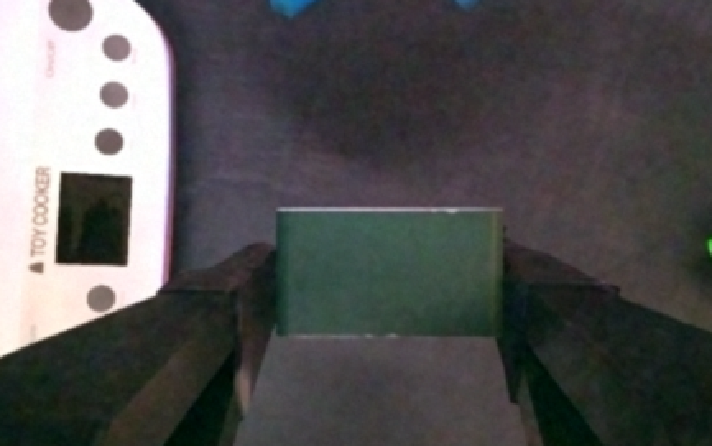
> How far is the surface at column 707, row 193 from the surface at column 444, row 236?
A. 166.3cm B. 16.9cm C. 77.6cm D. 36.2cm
B.
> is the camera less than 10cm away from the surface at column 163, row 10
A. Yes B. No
B.
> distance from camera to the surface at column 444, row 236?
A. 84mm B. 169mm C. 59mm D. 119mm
D.
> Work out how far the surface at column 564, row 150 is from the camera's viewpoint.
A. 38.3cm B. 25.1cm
B.
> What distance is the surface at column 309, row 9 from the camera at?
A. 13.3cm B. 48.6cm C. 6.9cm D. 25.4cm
D.
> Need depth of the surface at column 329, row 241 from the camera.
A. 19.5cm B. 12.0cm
B.
